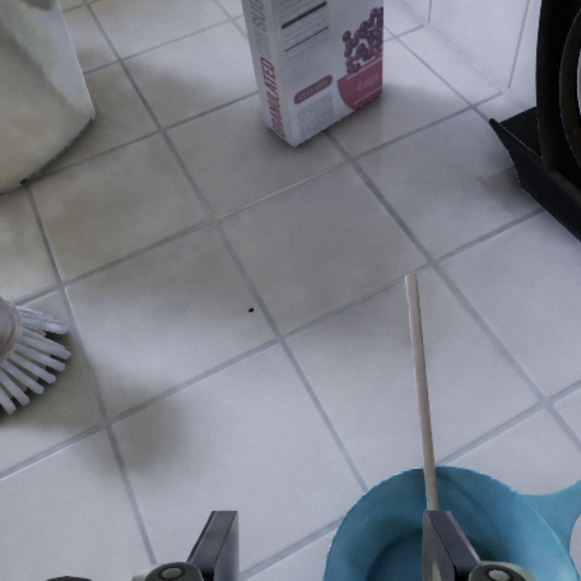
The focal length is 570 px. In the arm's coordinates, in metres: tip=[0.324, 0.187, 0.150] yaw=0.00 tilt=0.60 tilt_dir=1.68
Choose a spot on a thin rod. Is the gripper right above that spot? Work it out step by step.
Thin rod: at (417, 334)
Going straight down, the gripper lands at: (344, 579)
Offset right in the image ≈ 0.034 m
Offset up in the image ≈ 0.082 m
Image right, in the arm's axes = (cos(yaw), sin(yaw)) = (cos(0.00), sin(0.00)) = (1.000, 0.000)
Image up, in the arm's axes = (-sin(yaw), cos(yaw)) = (0.000, 1.000)
Move = offset right * image right + offset up * image up = 0.034 * (1.000, 0.000) + 0.082 * (0.000, 1.000) = (0.034, 0.082) m
New position = tip + move = (0.324, 0.187) + (0.034, 0.082) = (0.358, 0.269) m
Length of the move = sqrt(0.034^2 + 0.082^2) = 0.089 m
Lined up (within 0.02 m)? 0.089 >= 0.02, so no
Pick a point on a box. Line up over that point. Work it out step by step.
Box: at (338, 21)
Going straight down, the gripper lands at: (344, 579)
Offset right in the image ≈ 0.006 m
Offset up in the image ≈ 0.337 m
Image right, in the arm's axes = (cos(yaw), sin(yaw)) = (cos(0.00), sin(0.00)) = (1.000, 0.000)
Image up, in the arm's axes = (-sin(yaw), cos(yaw)) = (0.000, 1.000)
Move = offset right * image right + offset up * image up = 0.006 * (1.000, 0.000) + 0.337 * (0.000, 1.000) = (0.006, 0.337) m
New position = tip + move = (0.324, 0.187) + (0.006, 0.337) = (0.330, 0.524) m
Length of the move = sqrt(0.006^2 + 0.337^2) = 0.337 m
Lined up already (within 0.02 m)? 0.337 >= 0.02, so no
